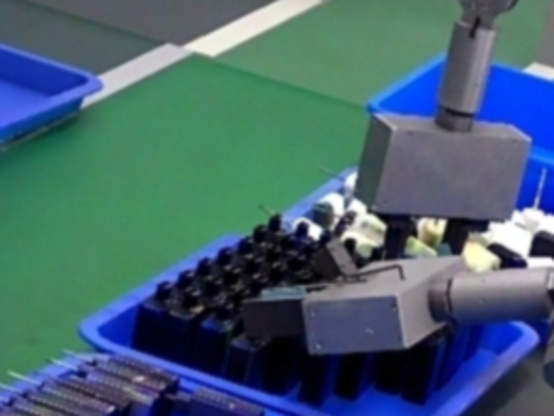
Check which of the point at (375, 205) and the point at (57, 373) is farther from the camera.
the point at (375, 205)

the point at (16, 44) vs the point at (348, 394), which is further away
the point at (16, 44)

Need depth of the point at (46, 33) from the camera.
3.59 meters

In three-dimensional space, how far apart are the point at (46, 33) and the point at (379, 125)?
0.79 meters

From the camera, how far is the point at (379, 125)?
2.90 meters

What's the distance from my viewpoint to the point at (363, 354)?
2.65 meters

